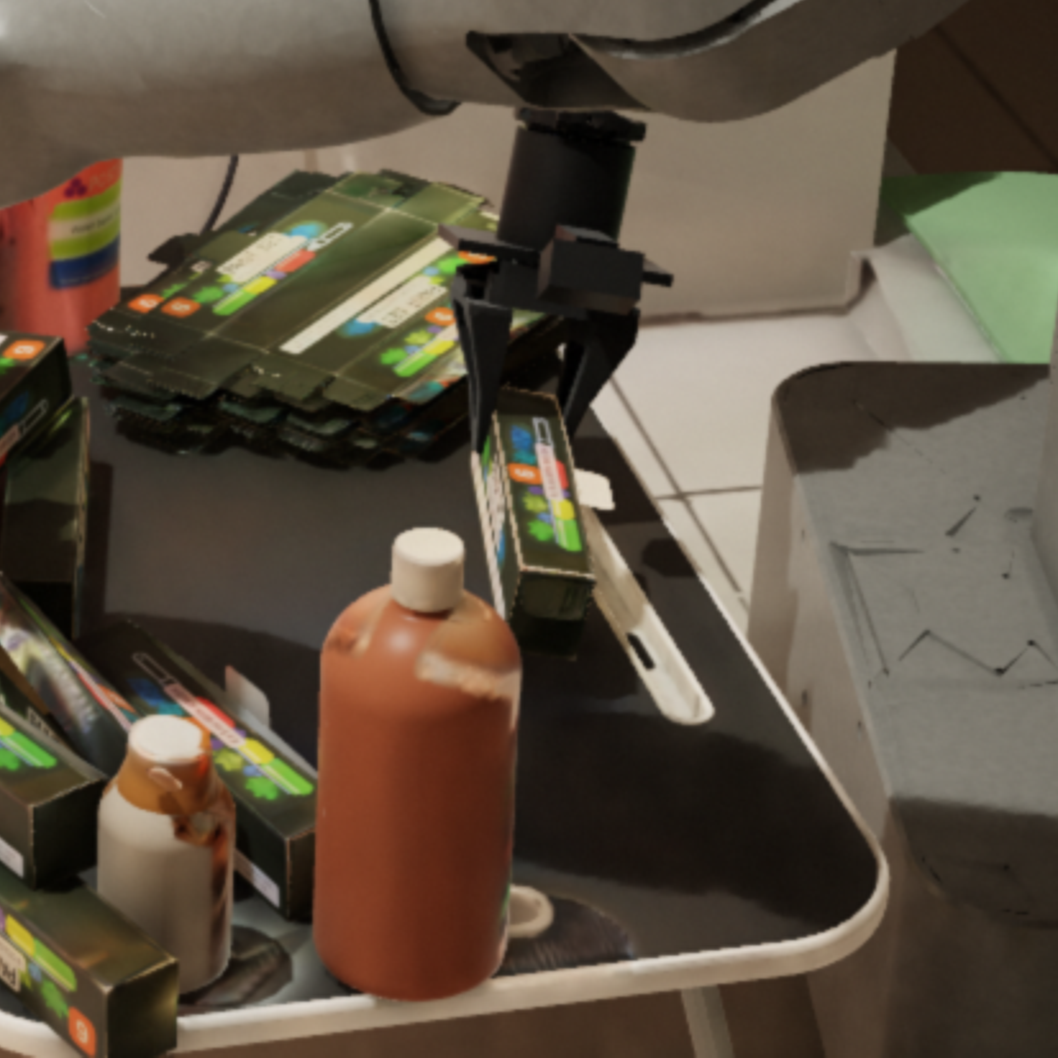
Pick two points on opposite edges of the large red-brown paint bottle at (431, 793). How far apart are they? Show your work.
Physical size ≈ 7.6 cm
Edge pixels: (317, 790), (514, 796)
Apparent size = √((514 - 317)² + (796 - 790)²) = 197 px
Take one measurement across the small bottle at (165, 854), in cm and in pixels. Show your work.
Physical size ≈ 5.3 cm
Edge pixels: (97, 854), (233, 854)
Apparent size = 233 - 97 = 136 px
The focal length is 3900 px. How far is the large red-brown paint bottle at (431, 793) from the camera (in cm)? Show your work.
Distance from the camera = focal length · physical size / apparent size = 3900 · 7.6 / 197 = 150.5 cm
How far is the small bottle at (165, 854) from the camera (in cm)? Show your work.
Distance from the camera = focal length · physical size / apparent size = 3900 · 5.3 / 136 = 152.0 cm
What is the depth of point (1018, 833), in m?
1.679
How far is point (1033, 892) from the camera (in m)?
1.642
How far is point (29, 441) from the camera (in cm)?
184.3
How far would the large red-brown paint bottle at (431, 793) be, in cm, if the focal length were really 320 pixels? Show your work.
Distance from the camera = focal length · physical size / apparent size = 320 · 7.6 / 197 = 12.3 cm
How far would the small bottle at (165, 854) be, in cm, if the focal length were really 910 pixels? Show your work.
Distance from the camera = focal length · physical size / apparent size = 910 · 5.3 / 136 = 35.5 cm
